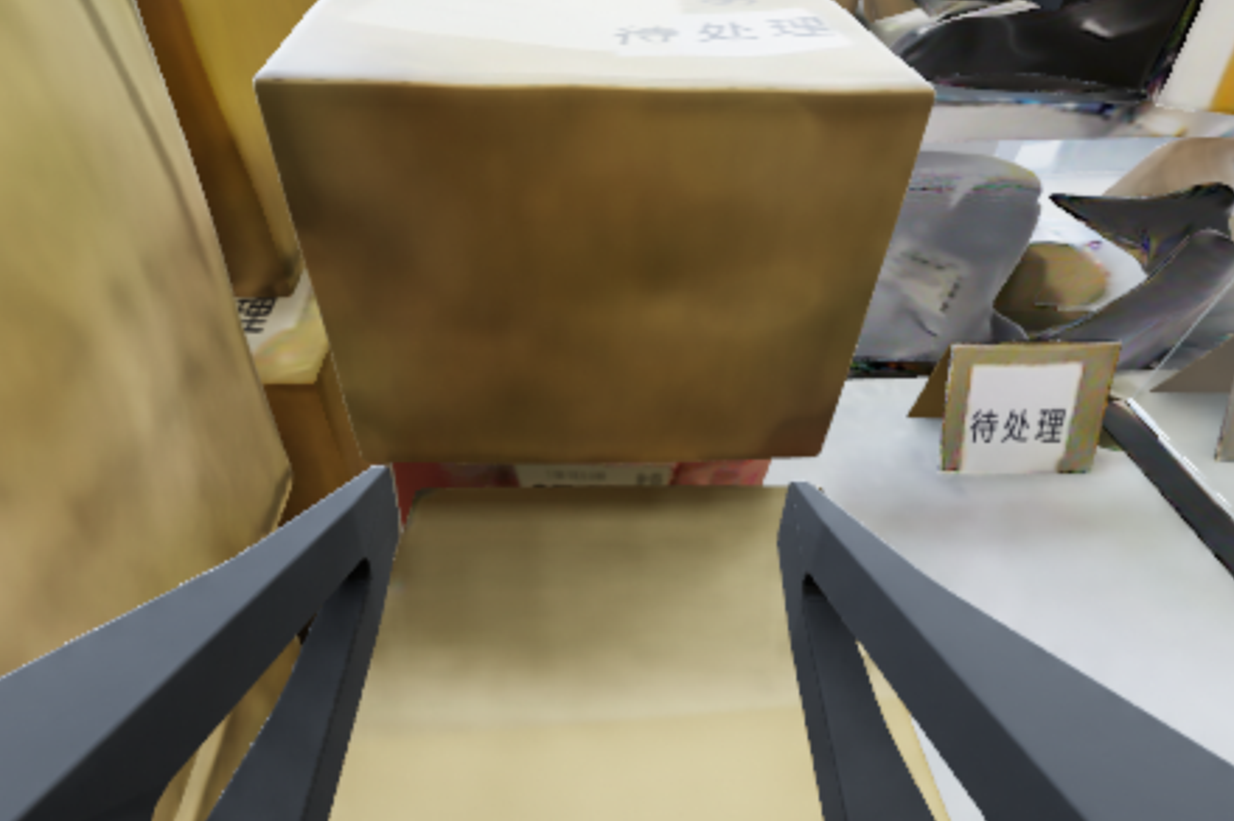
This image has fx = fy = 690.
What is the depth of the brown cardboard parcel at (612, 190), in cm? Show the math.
True size ≈ 13.7 cm
Edges: (283, 190), (905, 190)
Size in pixels = 905 − 283 = 622 px
Depth = focal length × true size / size in pixels = 690 × 13.7 / 622 = 15.2 cm
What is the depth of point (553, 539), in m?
0.216
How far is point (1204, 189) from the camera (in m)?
0.586
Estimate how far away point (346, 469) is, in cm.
23.2
